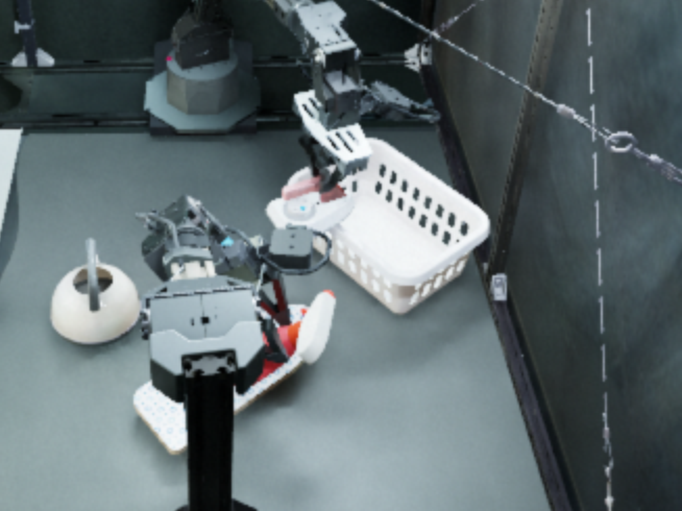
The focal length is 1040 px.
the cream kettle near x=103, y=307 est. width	12 centimeters.
